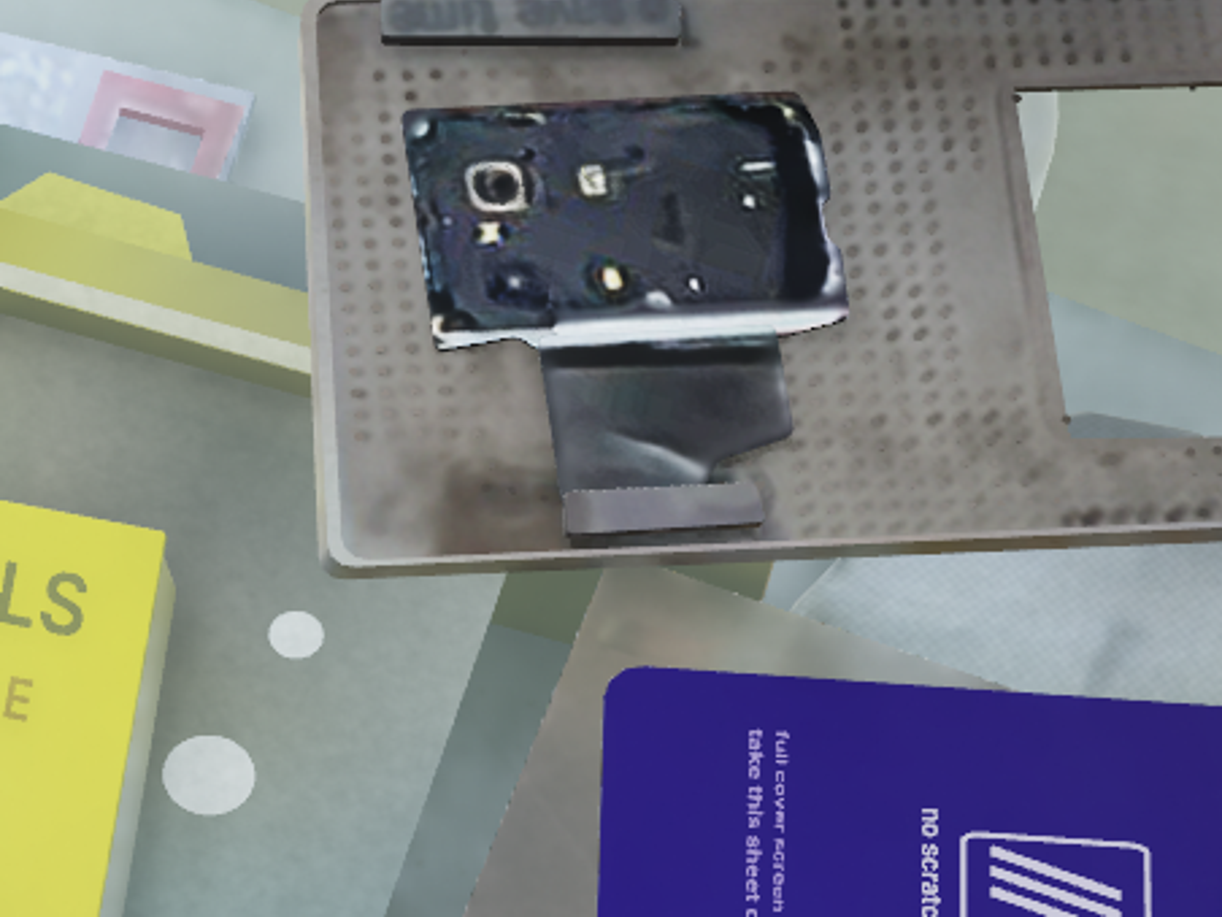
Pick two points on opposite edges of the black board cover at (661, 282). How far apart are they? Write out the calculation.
Physical size ≈ 6.8 cm
Endpoints: (430, 316), (843, 256)
Size in pixels = sqrt((843 - 430)^2 + (316 - 256)^2) = 417 px
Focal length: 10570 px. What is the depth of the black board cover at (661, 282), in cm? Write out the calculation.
Distance from the camera = focal length * physical size / size in pixels = 10570 * 6.8 / 417 = 172.4 cm
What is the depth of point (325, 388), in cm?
166.1
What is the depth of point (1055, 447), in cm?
168.3
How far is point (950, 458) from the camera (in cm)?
167.8
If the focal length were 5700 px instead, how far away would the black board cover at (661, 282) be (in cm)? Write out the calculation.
Distance from the camera = focal length * physical size / size in pixels = 5700 * 6.8 / 417 = 92.9 cm
